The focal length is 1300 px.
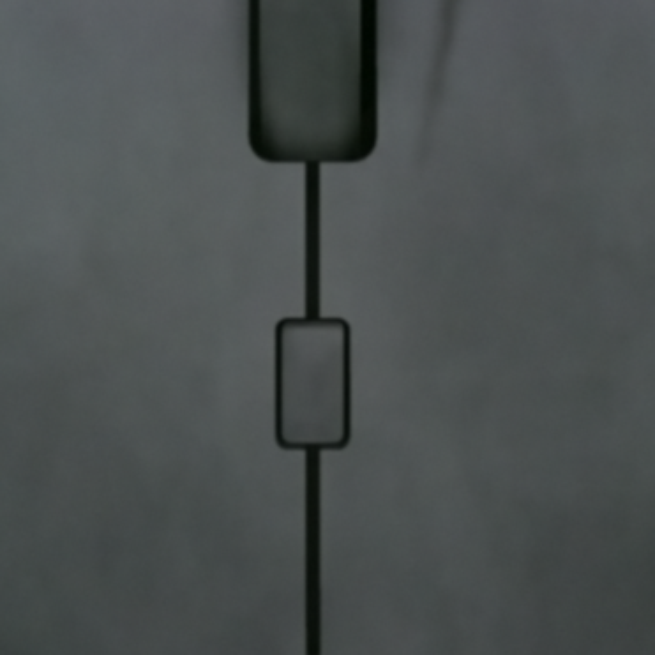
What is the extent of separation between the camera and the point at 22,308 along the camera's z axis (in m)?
0.066

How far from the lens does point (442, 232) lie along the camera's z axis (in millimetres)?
65

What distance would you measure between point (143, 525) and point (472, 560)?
0.017 meters

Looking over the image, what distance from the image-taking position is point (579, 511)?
0.066 m

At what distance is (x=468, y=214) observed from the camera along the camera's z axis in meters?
0.065

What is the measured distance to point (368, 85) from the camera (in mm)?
87

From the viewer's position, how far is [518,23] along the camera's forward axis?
6.6cm

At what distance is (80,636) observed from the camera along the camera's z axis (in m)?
0.066

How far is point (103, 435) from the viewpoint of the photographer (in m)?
0.065

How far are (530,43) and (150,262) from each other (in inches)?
0.87

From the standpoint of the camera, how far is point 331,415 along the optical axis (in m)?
0.064

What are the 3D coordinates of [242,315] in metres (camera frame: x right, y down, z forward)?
(-0.004, -0.001, 0.064)

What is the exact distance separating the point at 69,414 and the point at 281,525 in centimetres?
1.2

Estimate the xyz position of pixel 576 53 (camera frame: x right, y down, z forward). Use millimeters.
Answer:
(13, -14, 67)

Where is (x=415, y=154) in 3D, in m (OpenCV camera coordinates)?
(0.004, -0.009, 0.065)
